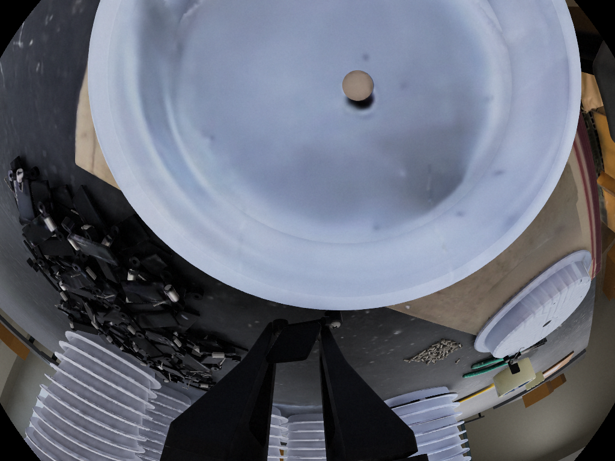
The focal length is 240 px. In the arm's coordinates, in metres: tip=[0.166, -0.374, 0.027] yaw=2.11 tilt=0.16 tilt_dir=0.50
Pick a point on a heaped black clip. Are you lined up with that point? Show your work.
Heaped black clip: at (32, 216)
Spot straight below the gripper: (299, 285)
Gap right in the picture ≈ -0.193 m
Gap up in the picture ≈ 0.065 m
Picture right, in the arm's axes = (cos(yaw), sin(yaw)) = (cos(2.11), sin(2.11)) = (-0.513, 0.858)
Picture up, in the arm's axes = (-sin(yaw), cos(yaw)) = (-0.858, -0.513)
Move = gap right × picture right + gap up × picture up = -0.193 × (-0.513, 0.858) + 0.065 × (-0.858, -0.513) = (0.043, -0.199) m
New position = tip + move = (0.166, -0.374) + (0.043, -0.199) = (0.209, -0.573) m
Distance to move = √(0.043² + (-0.199)²) = 0.204 m
Lined up (within 0.02 m)? 0.204 ≥ 0.02, so no
